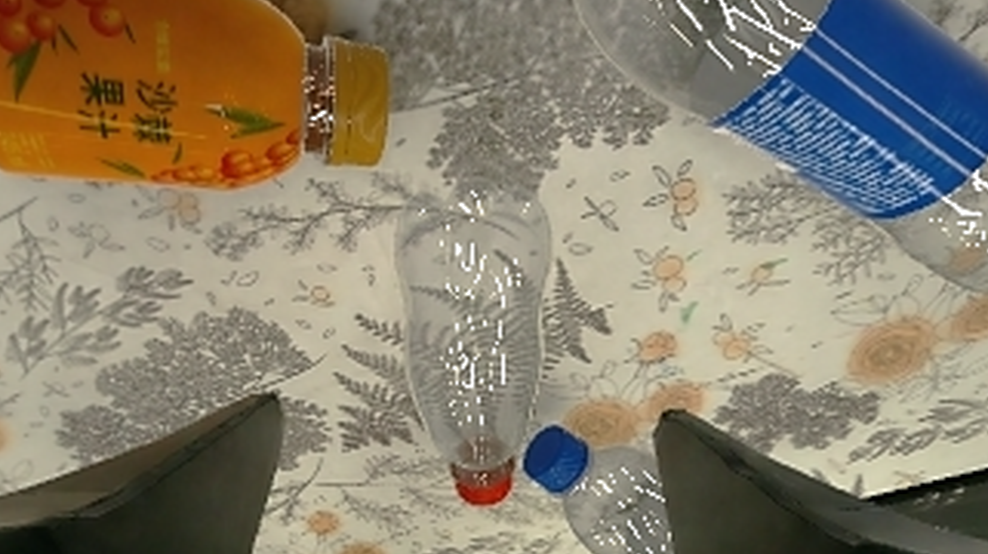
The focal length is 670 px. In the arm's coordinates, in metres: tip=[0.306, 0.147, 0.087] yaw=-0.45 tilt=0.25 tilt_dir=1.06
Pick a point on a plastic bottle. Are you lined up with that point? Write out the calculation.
Plastic bottle: pixel (155, 112)
Spot straight below the gripper: (465, 152)
Error right in the picture ≈ -0.088 m
Error up in the picture ≈ 0.033 m
Picture right, in the arm's axes = (cos(yaw), sin(yaw)) = (cos(-0.45), sin(-0.45)) = (0.900, -0.435)
Picture up, in the arm's axes = (-sin(yaw), cos(yaw)) = (0.435, 0.900)
Move = error right · picture right + error up · picture up = -0.088 · (0.900, -0.435) + 0.033 · (0.435, 0.900) = (-0.065, 0.068) m
Target = tip + move = (0.306, 0.147) + (-0.065, 0.068) = (0.241, 0.215) m
Length of the move = √((-0.065)² + 0.068²) = 0.094 m
Lined up (within 0.02 m)? 0.094 ≥ 0.02, so no
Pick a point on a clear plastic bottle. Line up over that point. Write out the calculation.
Clear plastic bottle: pixel (472, 389)
Spot straight below the gripper: (465, 152)
Error right in the picture ≈ 0.004 m
Error up in the picture ≈ -0.071 m
Picture right, in the arm's axes = (cos(yaw), sin(yaw)) = (cos(-0.45), sin(-0.45)) = (0.900, -0.435)
Picture up, in the arm's axes = (-sin(yaw), cos(yaw)) = (0.435, 0.900)
Move = error right · picture right + error up · picture up = 0.004 · (0.900, -0.435) + (-0.071) · (0.435, 0.900) = (-0.027, -0.066) m
Target = tip + move = (0.306, 0.147) + (-0.027, -0.066) = (0.279, 0.081) m
Length of the move = √((-0.027)² + (-0.066)²) = 0.071 m
Lined up before the move (within 0.02 m)? 0.071 ≥ 0.02, so no
